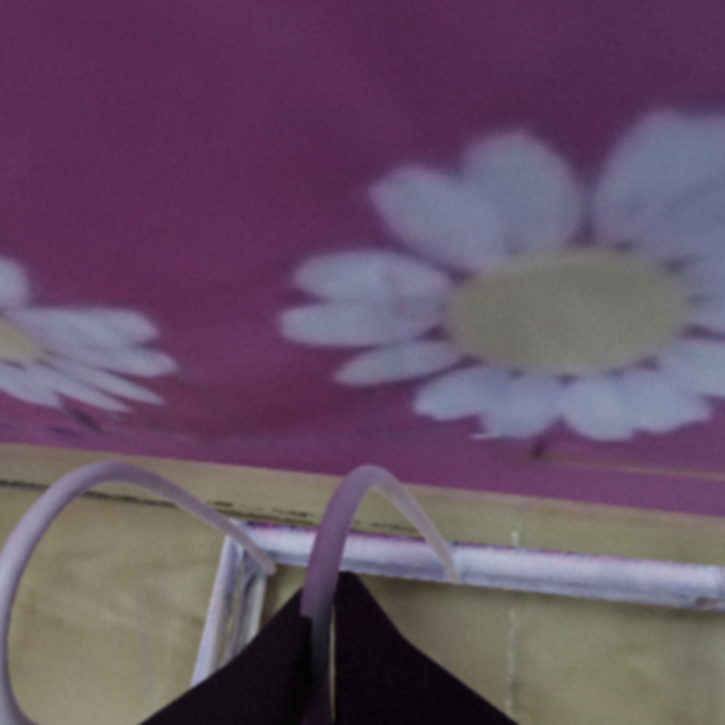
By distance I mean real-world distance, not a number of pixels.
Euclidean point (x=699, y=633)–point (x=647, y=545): 4 centimeters.
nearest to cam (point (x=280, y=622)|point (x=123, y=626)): Point (x=280, y=622).
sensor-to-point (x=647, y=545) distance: 30 centimeters.
